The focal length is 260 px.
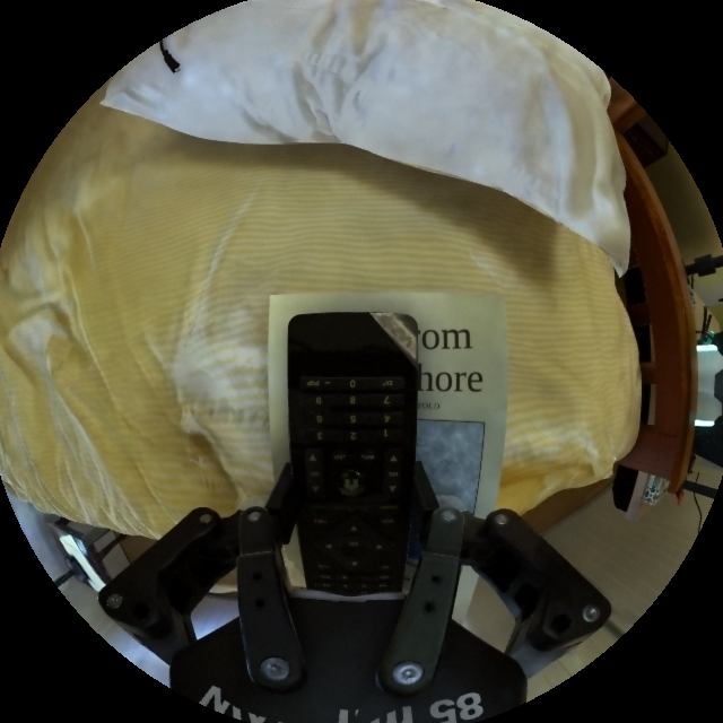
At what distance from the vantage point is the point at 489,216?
236 millimetres

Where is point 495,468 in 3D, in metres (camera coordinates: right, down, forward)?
(0.063, 0.051, 0.106)

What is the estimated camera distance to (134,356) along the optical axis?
0.595 ft

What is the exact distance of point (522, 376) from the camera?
0.199 m

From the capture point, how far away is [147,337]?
18.6cm

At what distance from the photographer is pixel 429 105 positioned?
13.0 centimetres

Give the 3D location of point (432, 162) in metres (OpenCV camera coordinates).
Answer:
(0.062, -0.176, 0.177)

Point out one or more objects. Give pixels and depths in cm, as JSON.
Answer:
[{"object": "black remote", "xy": [356, 502], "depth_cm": 10.5}]

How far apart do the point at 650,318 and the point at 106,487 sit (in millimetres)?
775

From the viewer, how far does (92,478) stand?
181 mm

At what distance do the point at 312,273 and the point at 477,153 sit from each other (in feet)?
0.579

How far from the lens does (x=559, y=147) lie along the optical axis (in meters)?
0.113

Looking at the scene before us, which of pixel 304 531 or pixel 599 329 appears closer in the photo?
pixel 304 531

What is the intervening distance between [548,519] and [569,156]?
176.8 centimetres

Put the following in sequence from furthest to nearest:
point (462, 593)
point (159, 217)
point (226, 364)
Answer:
point (159, 217) > point (226, 364) > point (462, 593)

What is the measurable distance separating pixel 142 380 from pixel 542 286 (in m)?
0.409

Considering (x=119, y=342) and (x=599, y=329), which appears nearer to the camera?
(x=119, y=342)

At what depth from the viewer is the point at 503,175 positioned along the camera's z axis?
154mm
